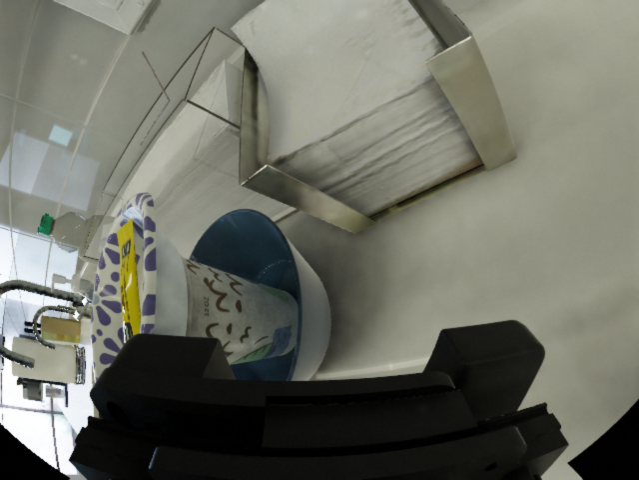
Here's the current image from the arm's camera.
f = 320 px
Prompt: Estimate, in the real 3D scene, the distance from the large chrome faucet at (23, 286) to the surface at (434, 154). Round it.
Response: Roughly 95 centimetres.

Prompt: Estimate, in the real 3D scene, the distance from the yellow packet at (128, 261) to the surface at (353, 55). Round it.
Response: Roughly 19 centimetres.

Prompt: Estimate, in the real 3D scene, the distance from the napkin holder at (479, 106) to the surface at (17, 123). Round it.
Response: Roughly 48 centimetres.

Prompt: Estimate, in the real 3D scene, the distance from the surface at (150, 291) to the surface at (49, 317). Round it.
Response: Roughly 150 centimetres.

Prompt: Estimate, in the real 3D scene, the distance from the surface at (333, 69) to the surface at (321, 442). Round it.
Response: Roughly 20 centimetres.

